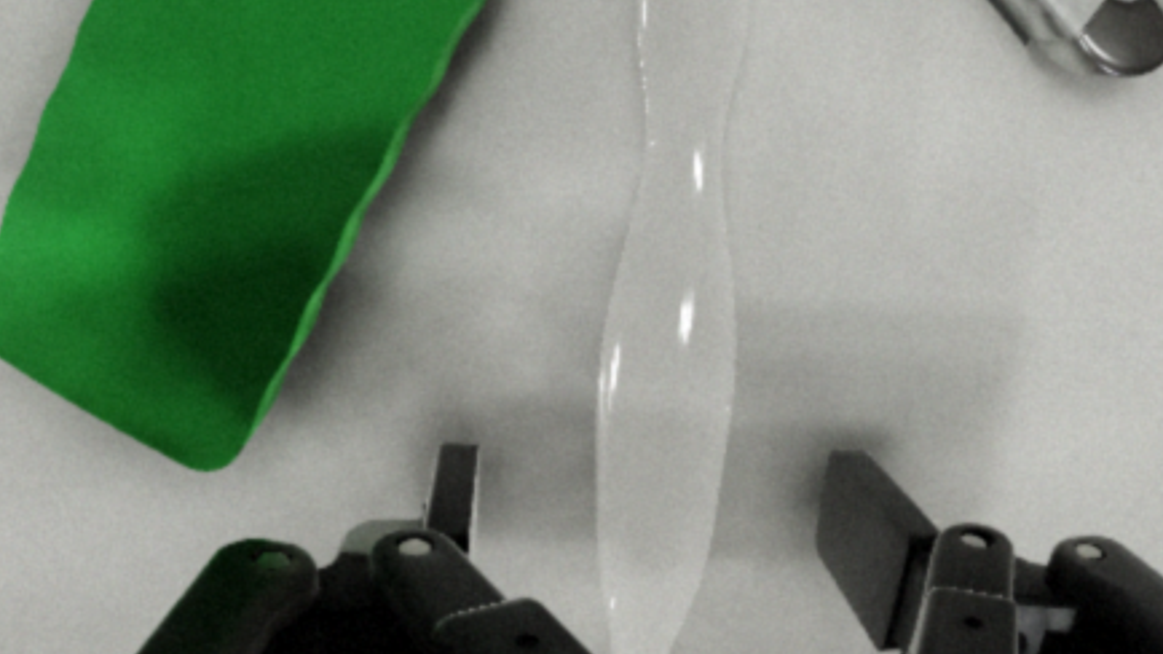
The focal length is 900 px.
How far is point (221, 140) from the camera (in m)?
0.135
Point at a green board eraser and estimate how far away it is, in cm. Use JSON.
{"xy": [247, 60], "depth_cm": 13.3}
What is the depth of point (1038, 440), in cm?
16.0
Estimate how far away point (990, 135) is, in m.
0.149
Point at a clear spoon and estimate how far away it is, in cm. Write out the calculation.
Pixel: (668, 454)
Edges: (608, 313), (733, 320)
Size in the image = √((733 - 608)² + (320 - 313)²) = 125 px
Actual size ≈ 2.2 cm
Depth = focal length × actual size / size in the image = 900 × 2.2 / 125 = 15.8 cm
